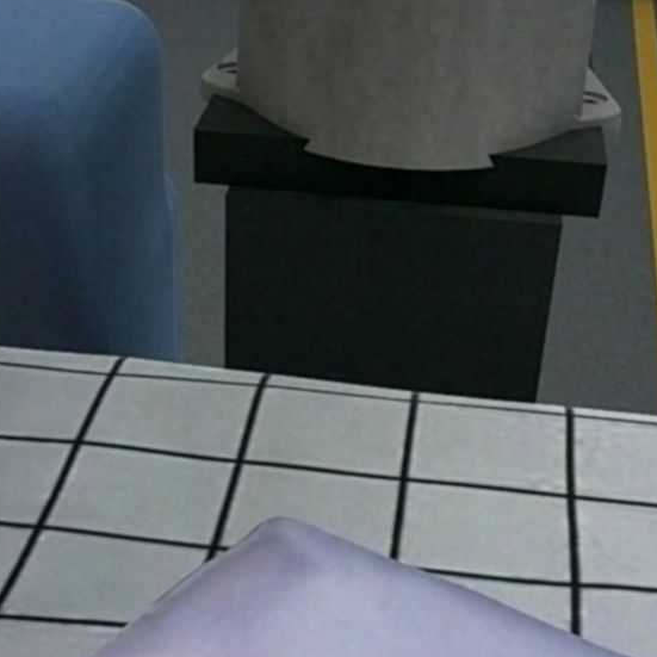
> How far off is point (535, 388) from whoever took this picture? Use centimeters. Just the number.
59.7
> Report the depth value at point (577, 104). Use centimeters. Just the number.
58.7
> What's the length of the vector from point (433, 277) to point (527, 29)? Use centimeters. Just the number.
10.7
> Does point (397, 643) sit beyond the 9.9 centimetres mark from the camera? Return a boolean.
true
